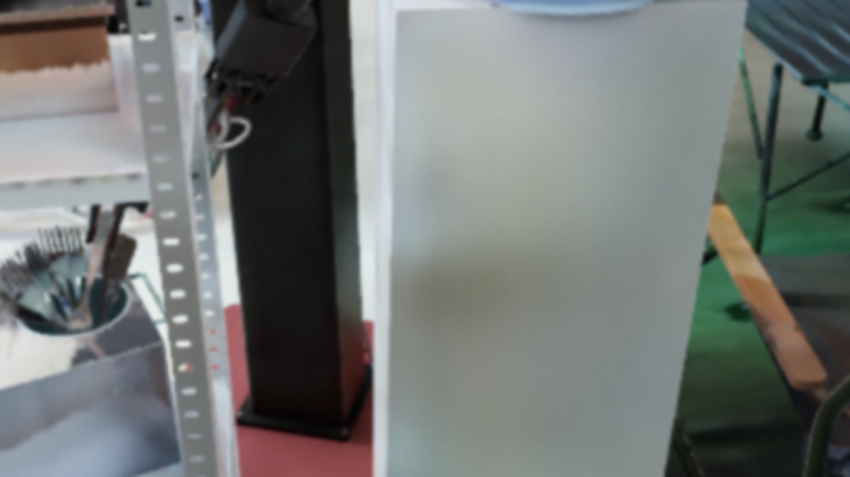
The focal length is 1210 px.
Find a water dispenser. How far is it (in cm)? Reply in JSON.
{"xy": [595, 194], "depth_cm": 109.5}
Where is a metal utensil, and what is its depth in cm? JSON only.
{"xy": [84, 318], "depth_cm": 122.6}
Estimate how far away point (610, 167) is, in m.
1.081
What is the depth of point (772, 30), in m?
2.146
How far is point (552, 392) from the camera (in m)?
1.212
